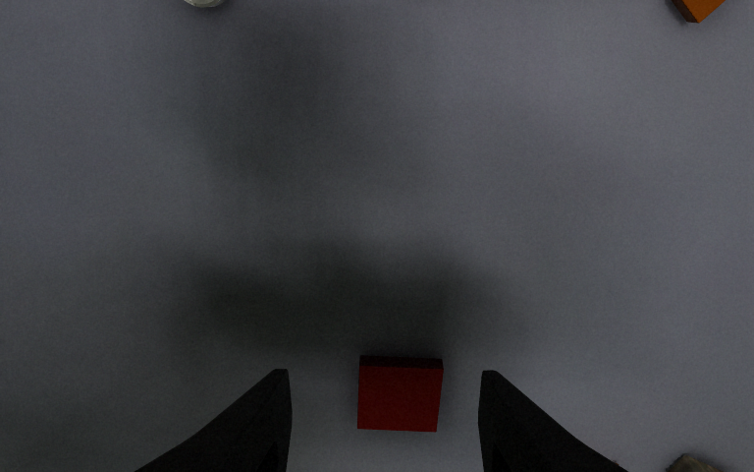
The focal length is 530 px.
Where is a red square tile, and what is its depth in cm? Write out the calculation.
Pixel: (391, 380)
Endpoints: (358, 392), (440, 395)
Span in the image = √((440 − 358)² + (395 − 392)²) = 82 px
Real span ≈ 2.6 cm
Distance = focal length × real span / span in the image = 530 × 2.6 / 82 = 16.8 cm
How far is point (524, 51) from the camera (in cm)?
12.7
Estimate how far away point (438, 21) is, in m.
0.124
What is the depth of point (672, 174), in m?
0.139
